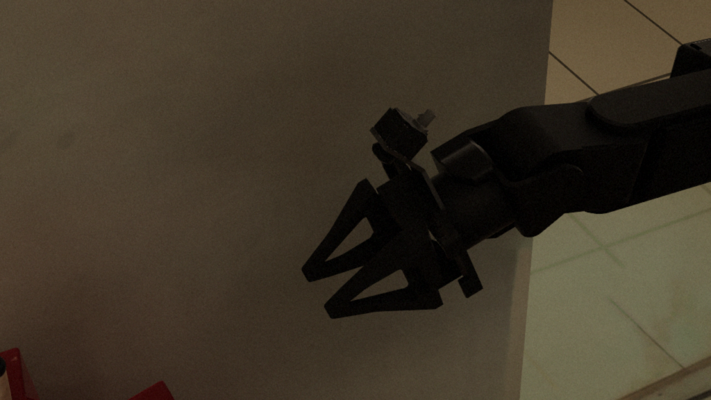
What is the distance between the camera and point (x=578, y=198)?
1: 23 centimetres
2: 222 centimetres
3: 104 centimetres
4: 49 centimetres
3

What's the distance from my viewpoint to point (x=455, y=195)?
1: 103 centimetres
2: 378 centimetres
3: 54 centimetres
4: 197 centimetres
1

What is the depth value of point (x=342, y=262)?
1: 107 centimetres
2: 72 centimetres
1

what depth is point (x=404, y=206) at
1: 226 centimetres
2: 497 centimetres
3: 103 centimetres
4: 1093 centimetres
3

